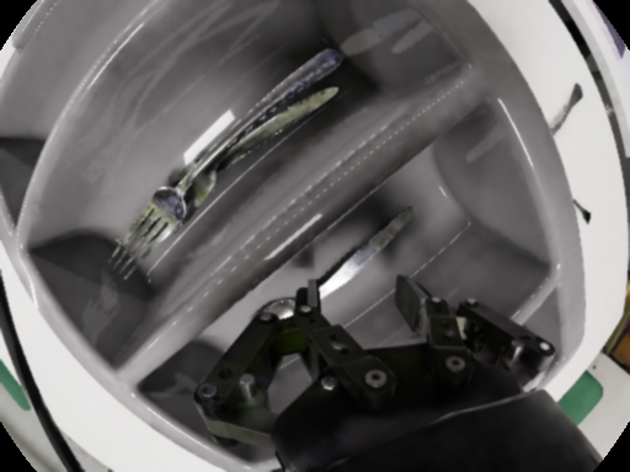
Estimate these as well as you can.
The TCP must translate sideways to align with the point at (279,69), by 2.1 in to the left.
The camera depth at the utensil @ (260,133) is 6.1 in.
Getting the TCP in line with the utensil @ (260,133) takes 2.5 in to the left and 4.1 in up.
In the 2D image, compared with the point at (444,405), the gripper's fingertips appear higher.
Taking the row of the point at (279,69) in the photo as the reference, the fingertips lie below it.
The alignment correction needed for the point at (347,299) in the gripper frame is 0.0 in to the left and 0.9 in down.
